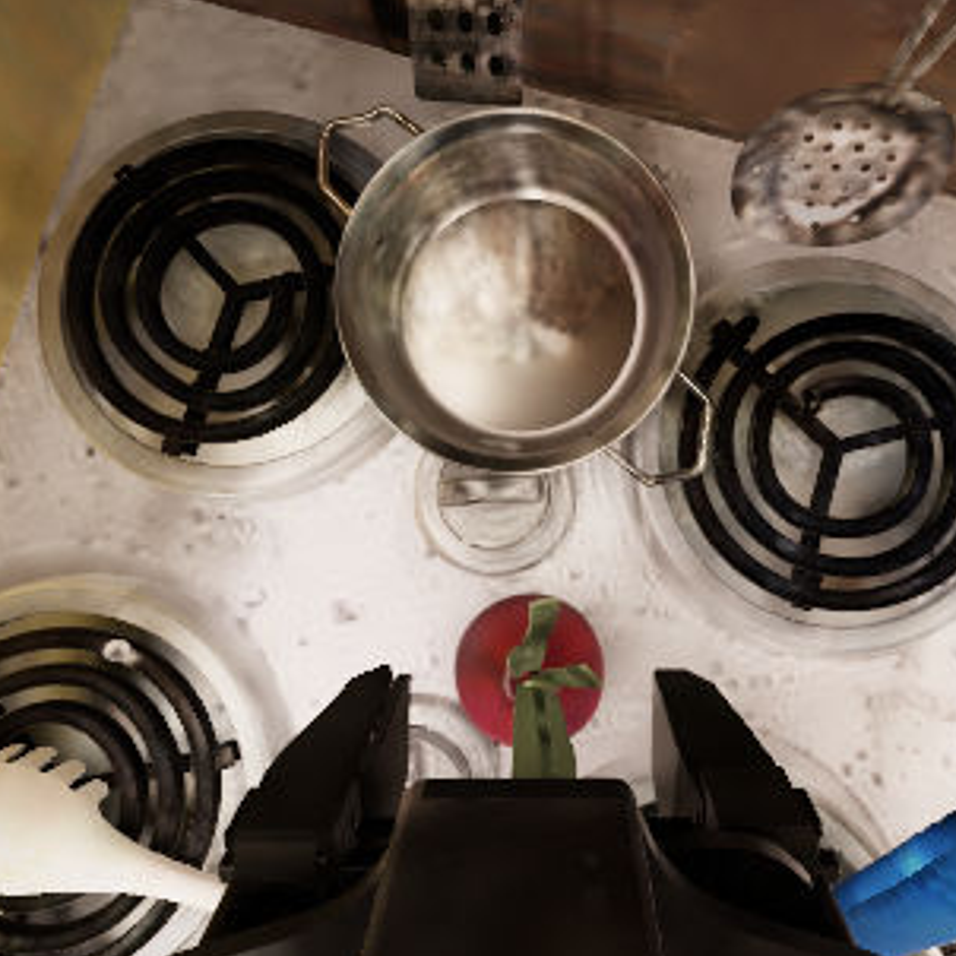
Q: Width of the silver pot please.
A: around 10.0 centimetres
